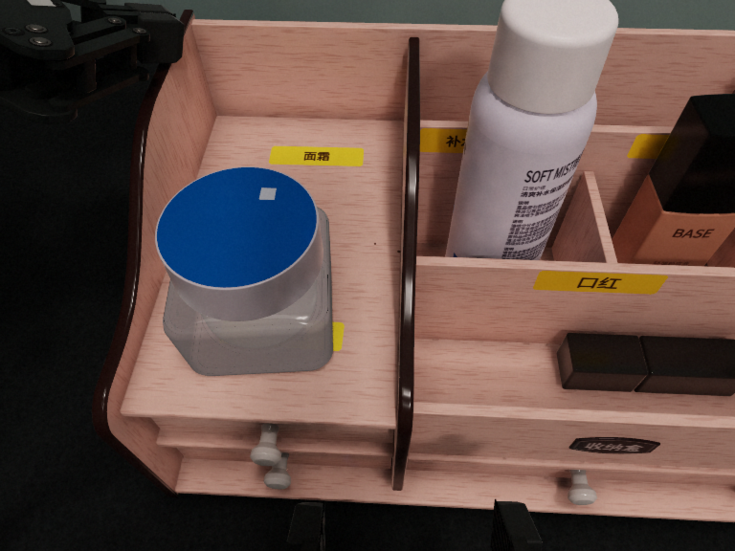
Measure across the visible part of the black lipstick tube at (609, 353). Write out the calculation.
Actual size ≈ 2.6 cm
Edge pixels: (608, 391), (611, 333)
Size in pixels = √((611 − 608)² + (391 − 333)²) = 58 px
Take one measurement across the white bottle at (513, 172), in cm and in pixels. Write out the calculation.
Actual size ≈ 4.1 cm
Edge pixels: (461, 163), (570, 183)
Size in pixels = √((570 − 461)² + (183 − 163)²) = 111 px
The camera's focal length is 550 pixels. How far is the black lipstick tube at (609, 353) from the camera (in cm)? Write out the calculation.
Distance from the camera = focal length × actual size / size in pixels = 550 × 2.6 / 58 = 24.7 cm
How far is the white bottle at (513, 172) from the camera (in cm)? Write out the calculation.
Distance from the camera = focal length × actual size / size in pixels = 550 × 4.1 / 111 = 20.3 cm
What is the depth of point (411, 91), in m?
0.239
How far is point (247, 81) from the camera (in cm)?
28.9
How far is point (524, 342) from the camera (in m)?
0.268
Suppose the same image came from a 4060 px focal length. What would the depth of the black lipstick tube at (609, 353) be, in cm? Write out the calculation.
Distance from the camera = focal length × actual size / size in pixels = 4060 × 2.6 / 58 = 182.0 cm
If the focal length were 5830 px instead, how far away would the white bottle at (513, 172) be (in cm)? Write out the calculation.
Distance from the camera = focal length × actual size / size in pixels = 5830 × 4.1 / 111 = 215.3 cm
